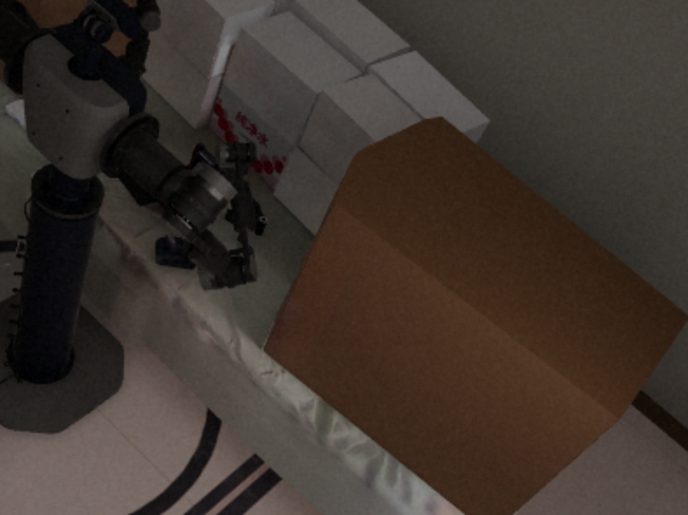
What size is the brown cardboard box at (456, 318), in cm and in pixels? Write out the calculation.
True size ~ 82.2 cm
Edges: (326, 213), (602, 435)
Apparent size = sqrt((602 - 326)**2 + (435 - 213)**2) = 354 px
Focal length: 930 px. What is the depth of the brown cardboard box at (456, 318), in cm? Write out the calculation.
Distance from the camera = focal length * true size / apparent size = 930 * 82.2 / 354 = 215.9 cm
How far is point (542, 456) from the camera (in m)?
2.26
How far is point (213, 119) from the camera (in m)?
3.15
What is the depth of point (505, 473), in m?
2.37
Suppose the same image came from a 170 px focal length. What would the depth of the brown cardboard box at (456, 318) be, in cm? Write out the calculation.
Distance from the camera = focal length * true size / apparent size = 170 * 82.2 / 354 = 39.5 cm
